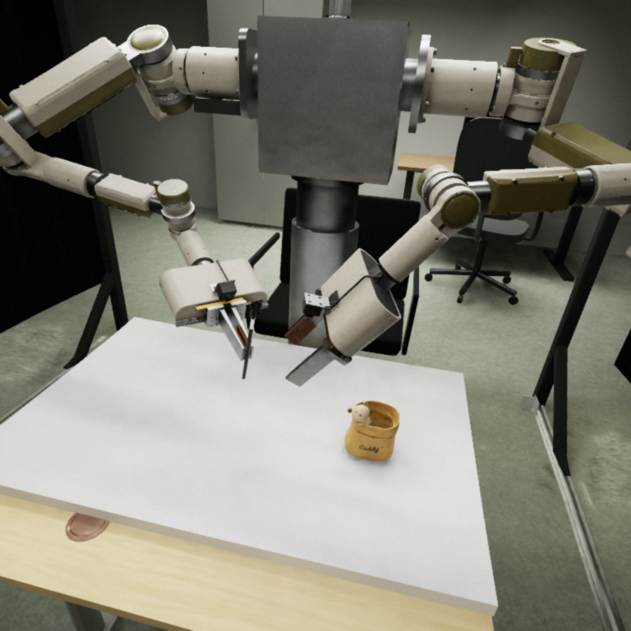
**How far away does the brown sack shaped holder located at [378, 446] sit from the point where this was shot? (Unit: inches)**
27.0

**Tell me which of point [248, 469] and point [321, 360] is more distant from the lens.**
point [248, 469]

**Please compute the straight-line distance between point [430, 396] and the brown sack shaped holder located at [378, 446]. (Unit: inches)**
9.2

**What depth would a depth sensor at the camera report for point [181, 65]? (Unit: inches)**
34.1

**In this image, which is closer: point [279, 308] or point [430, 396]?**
point [430, 396]

